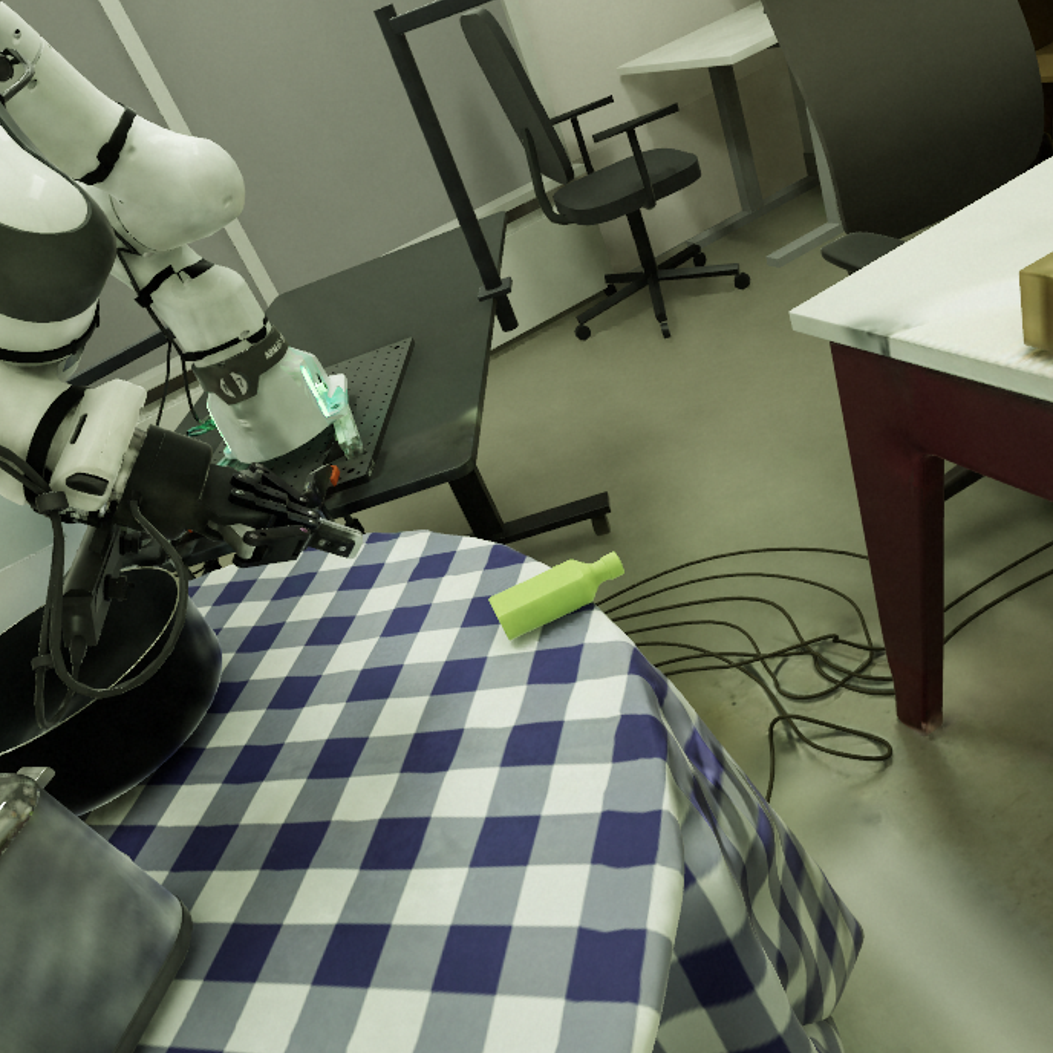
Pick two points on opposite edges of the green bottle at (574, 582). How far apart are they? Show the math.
Physical size ≈ 11.8 cm
Edges: (498, 619), (621, 561)
Size in pixels = √((621 − 498)² + (619 − 561)²) = 136 px
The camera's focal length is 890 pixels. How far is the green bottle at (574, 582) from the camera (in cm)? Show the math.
Distance = focal length × physical size / size in pixels = 890 × 11.8 / 136 = 77.2 cm
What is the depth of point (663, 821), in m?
0.567
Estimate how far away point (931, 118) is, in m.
1.627
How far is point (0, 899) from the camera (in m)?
0.497
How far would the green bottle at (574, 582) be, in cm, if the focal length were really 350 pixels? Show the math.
Distance = focal length × physical size / size in pixels = 350 × 11.8 / 136 = 30.4 cm
